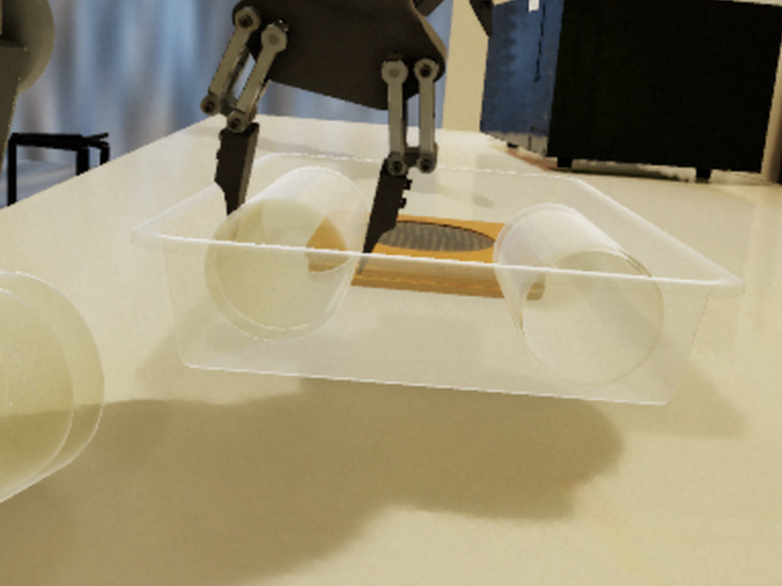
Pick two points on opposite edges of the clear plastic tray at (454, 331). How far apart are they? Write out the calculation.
Physical size: about 21.7 cm
Edges: (163, 254), (708, 298)
Size in pixels = sqrt((708 - 163)^2 + (298 - 254)^2) = 547 px
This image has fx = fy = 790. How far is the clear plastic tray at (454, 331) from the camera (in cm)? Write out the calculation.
Distance = focal length * physical size / size in pixels = 790 * 21.7 / 547 = 31.3 cm
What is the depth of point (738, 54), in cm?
122.4
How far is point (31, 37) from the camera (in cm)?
71.6
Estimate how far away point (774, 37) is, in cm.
122.5
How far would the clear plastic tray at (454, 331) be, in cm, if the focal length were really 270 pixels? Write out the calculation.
Distance = focal length * physical size / size in pixels = 270 * 21.7 / 547 = 10.7 cm
